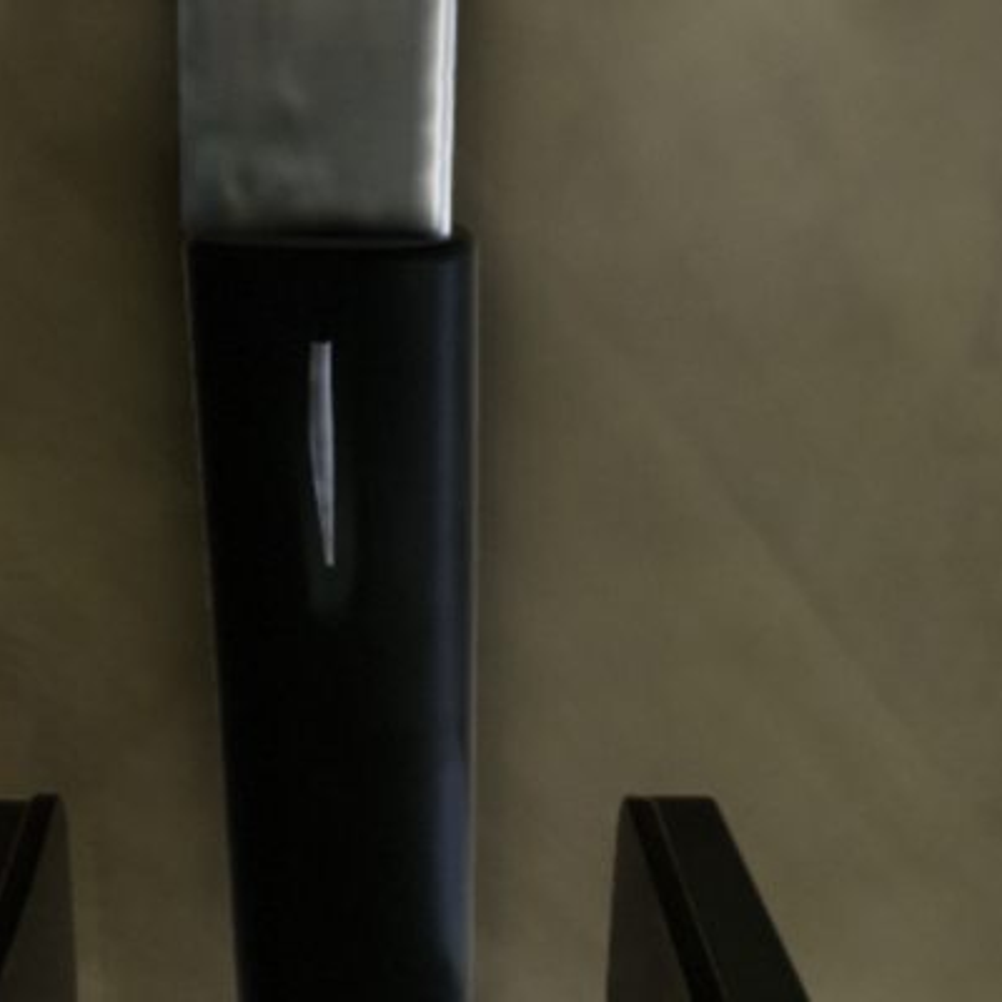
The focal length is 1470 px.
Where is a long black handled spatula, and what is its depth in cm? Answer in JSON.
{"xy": [281, 397], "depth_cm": 13.1}
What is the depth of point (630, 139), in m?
0.129
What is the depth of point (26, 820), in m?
0.104
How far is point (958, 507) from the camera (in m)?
0.140
